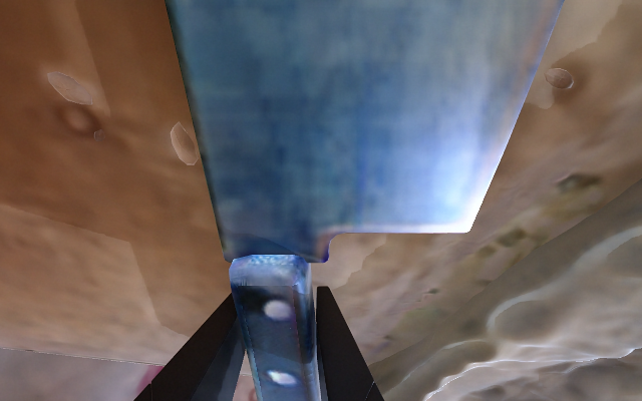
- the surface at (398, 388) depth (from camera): 0.103 m
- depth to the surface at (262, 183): 0.061 m
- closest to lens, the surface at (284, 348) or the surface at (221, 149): the surface at (221, 149)
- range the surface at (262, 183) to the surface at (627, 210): 0.091 m
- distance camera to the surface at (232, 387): 0.076 m
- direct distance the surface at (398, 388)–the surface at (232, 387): 0.066 m
